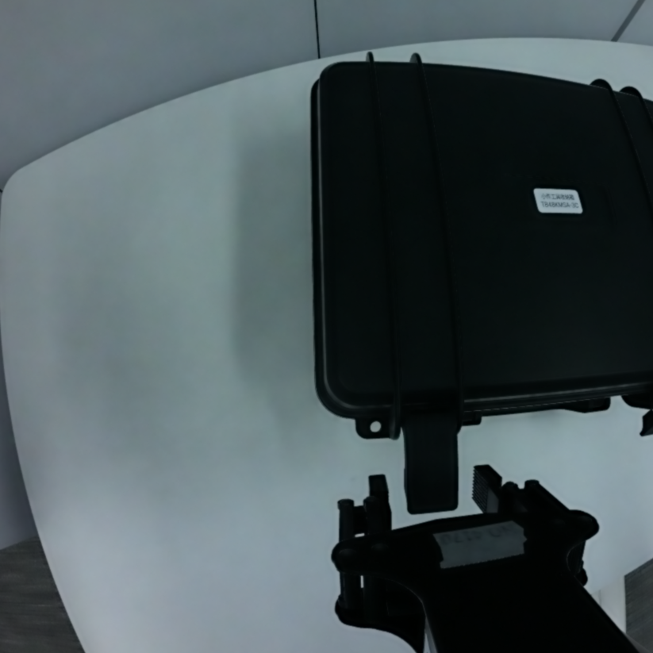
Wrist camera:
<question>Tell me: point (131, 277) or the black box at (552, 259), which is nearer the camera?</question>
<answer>the black box at (552, 259)</answer>
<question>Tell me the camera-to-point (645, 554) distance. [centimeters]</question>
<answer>27.6 cm</answer>
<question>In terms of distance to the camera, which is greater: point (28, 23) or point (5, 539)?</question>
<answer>point (5, 539)</answer>
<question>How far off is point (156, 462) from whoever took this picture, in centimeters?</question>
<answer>31.0 cm</answer>
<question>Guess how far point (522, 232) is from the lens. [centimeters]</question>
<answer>19.9 cm</answer>
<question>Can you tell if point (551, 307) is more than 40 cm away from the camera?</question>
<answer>no</answer>
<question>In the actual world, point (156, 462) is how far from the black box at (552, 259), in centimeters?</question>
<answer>31.5 cm</answer>
